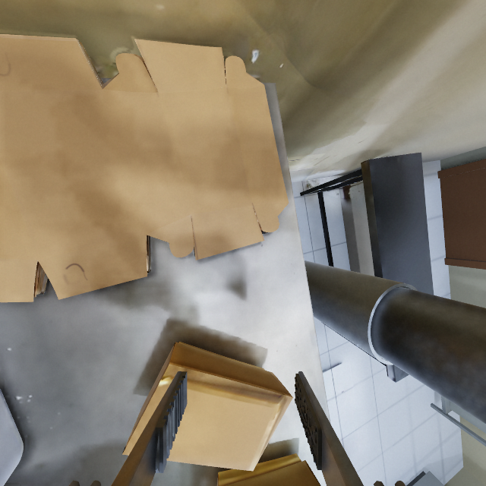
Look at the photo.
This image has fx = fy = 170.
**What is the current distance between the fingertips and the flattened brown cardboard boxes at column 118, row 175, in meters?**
0.217 m

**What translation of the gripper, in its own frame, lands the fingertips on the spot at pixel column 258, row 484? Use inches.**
right by 0.9 in, then down by 8.0 in, then forward by 3.6 in

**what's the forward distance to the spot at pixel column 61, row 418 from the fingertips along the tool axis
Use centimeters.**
5.6 cm

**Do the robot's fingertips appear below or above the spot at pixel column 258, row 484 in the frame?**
above

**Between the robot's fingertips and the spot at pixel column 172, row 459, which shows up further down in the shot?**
the spot at pixel column 172, row 459

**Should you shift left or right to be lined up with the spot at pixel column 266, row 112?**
right

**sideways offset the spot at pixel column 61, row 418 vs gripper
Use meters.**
left by 0.192 m

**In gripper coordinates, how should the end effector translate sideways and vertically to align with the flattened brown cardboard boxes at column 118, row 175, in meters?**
left by 0.122 m, then up by 0.173 m

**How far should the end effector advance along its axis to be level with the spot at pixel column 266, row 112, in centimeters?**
8.8 cm

